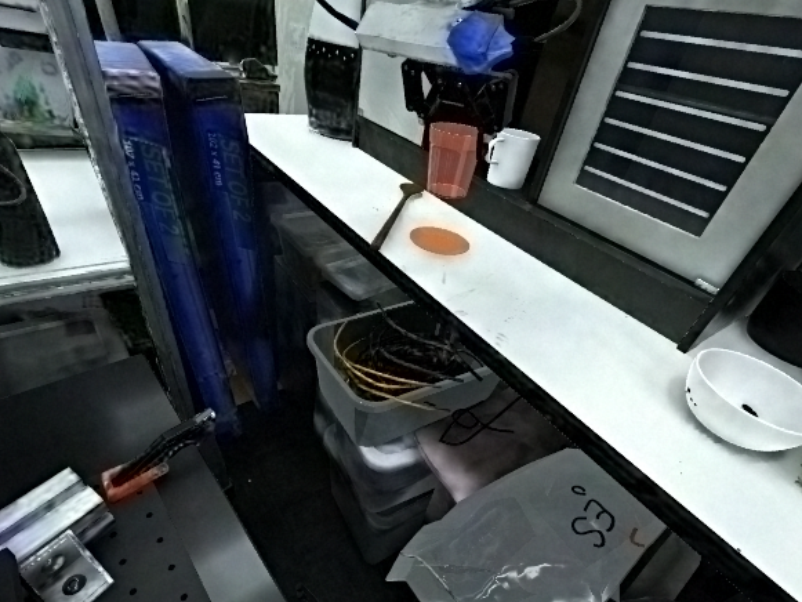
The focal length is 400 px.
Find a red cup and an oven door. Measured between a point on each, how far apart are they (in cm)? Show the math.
Red cup: at (460, 162), depth ~ 51.6 cm
Oven door: at (692, 124), depth ~ 45.9 cm
Offset across the image ~ 26.1 cm
Depth offset = 51.6 - 45.9 = 5.7 cm
Distance = sqrt(offset across the image**2 + depth offset**2) = sqrt(26.1**2 + 5.7**2) = 26.7 cm
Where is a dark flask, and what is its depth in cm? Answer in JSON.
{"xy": [7, 209], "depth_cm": 59.2}
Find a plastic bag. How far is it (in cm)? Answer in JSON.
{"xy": [510, 555], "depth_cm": 36.7}
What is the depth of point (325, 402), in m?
1.185
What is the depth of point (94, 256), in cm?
70.6
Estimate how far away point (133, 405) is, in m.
0.419
